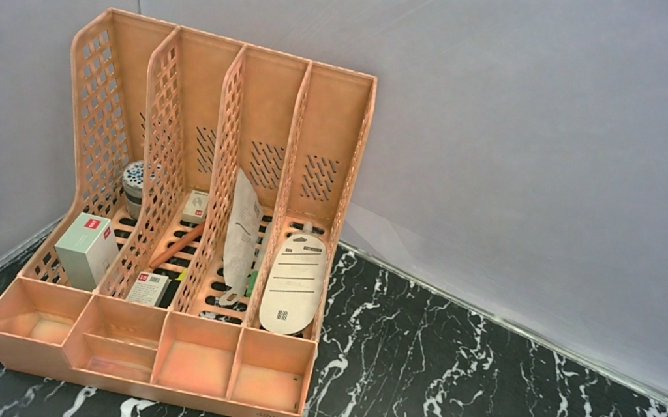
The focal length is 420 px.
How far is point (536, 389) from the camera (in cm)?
57.5
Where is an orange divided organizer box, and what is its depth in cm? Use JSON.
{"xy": [168, 74], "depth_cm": 50.8}
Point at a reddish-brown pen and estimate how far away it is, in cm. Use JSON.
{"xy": [193, 232], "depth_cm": 62.5}
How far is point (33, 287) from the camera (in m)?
0.460
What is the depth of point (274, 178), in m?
0.649
